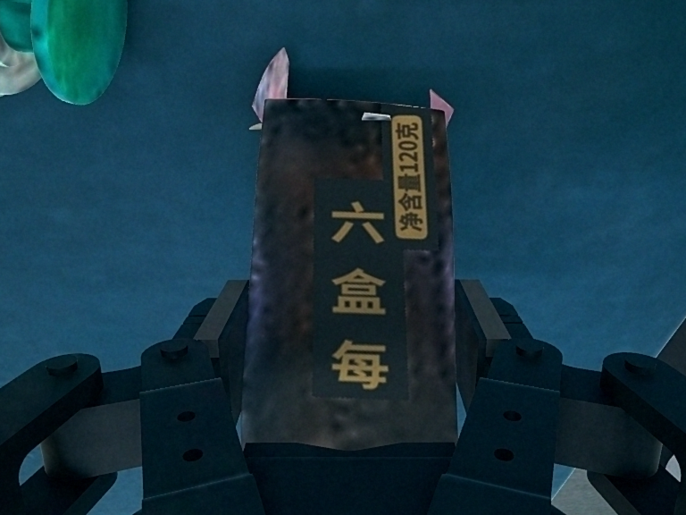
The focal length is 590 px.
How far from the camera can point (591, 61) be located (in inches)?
6.88

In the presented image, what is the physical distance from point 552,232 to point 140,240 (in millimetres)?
159

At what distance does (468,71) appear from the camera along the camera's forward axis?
0.18 metres

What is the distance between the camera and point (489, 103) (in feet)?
0.61

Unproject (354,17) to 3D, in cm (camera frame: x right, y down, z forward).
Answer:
(0.3, -6.7, 16.4)

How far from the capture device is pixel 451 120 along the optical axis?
0.19 meters

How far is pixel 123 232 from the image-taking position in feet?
0.74

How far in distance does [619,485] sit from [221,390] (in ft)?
0.23

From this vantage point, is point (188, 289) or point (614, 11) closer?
point (614, 11)

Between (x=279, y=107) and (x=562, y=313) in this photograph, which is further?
(x=562, y=313)

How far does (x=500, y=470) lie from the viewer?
7.1cm

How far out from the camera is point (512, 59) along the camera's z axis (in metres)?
0.17

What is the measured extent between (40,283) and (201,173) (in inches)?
3.79

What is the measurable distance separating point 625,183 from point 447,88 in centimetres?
8.0

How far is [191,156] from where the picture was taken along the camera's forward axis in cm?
20.0

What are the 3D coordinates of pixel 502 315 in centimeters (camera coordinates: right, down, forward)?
(3.7, 1.4, 13.8)

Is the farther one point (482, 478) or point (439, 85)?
point (439, 85)

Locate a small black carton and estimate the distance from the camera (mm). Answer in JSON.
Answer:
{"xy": [383, 206], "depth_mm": 148}
